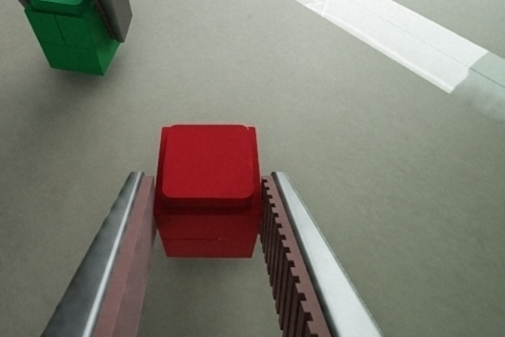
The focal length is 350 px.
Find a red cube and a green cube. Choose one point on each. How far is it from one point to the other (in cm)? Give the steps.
Red cube: pixel (199, 173), depth: about 10.4 cm
Green cube: pixel (90, 47), depth: about 18.1 cm
Offset across the image: about 7.8 cm
Depth offset = 18.1 - 10.4 = 7.7 cm
Distance = sqrt(offset across the image^2 + depth offset^2) = sqrt(7.8^2 + 7.7^2) = 11.0 cm
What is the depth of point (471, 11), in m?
0.249
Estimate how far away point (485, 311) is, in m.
0.136
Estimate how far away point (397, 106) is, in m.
0.197
